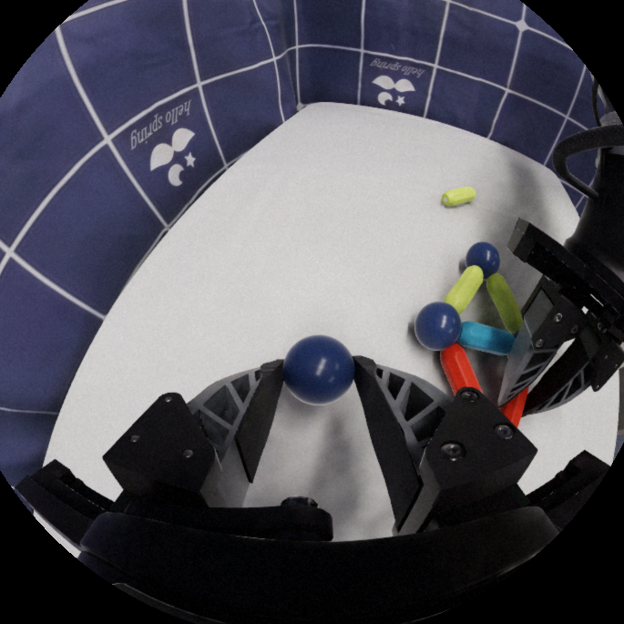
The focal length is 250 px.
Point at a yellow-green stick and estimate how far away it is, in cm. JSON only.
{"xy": [501, 299], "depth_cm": 15.4}
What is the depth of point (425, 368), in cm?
15.6
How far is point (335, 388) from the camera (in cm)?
9.8
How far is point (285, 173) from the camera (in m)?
0.293
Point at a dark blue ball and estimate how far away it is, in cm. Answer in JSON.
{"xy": [323, 374], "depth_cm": 9.7}
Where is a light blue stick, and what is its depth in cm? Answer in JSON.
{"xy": [481, 333], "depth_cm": 13.8}
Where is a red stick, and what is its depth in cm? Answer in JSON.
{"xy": [455, 367], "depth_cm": 13.4}
